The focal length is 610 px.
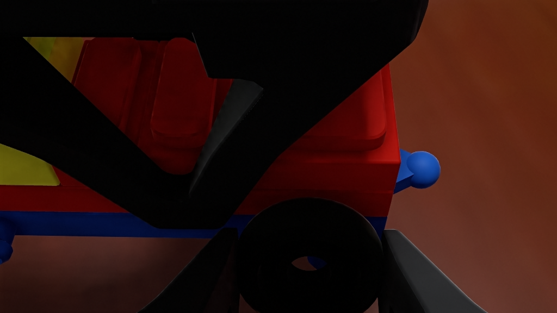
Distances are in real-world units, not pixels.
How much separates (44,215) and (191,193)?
0.126ft

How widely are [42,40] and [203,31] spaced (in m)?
0.07

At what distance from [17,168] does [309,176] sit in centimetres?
5.3

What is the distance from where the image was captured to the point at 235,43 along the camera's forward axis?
0.183ft

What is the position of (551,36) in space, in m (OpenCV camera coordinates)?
(0.137, -0.061, 0.308)

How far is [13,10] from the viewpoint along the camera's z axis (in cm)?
5.3

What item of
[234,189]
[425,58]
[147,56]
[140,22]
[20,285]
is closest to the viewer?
[140,22]

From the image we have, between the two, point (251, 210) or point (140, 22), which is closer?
point (140, 22)

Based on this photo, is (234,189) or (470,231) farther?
(470,231)

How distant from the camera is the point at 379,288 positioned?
113 mm

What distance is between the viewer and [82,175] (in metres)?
0.10

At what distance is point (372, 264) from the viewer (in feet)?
0.36

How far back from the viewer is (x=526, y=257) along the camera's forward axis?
0.23 metres

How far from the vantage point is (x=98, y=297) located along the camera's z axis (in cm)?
22.6

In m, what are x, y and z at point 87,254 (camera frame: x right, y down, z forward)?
(-0.074, 0.038, 0.237)

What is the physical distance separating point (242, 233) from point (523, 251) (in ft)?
0.52

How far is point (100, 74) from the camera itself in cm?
11.6
